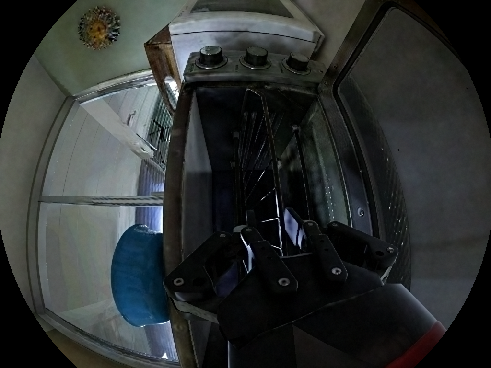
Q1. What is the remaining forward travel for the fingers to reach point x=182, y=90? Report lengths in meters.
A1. approximately 0.06 m

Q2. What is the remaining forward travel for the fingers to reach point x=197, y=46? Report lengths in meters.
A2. approximately 0.16 m

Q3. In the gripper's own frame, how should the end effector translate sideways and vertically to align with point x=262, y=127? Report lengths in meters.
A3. 0.01 m right, 0.10 m up

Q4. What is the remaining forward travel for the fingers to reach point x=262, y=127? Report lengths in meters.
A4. approximately 0.14 m

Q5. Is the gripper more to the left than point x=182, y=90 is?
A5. no

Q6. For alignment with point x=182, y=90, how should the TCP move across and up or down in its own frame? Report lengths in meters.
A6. 0.10 m left, 0.14 m up

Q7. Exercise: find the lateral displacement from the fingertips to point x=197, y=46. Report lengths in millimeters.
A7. 104 mm left

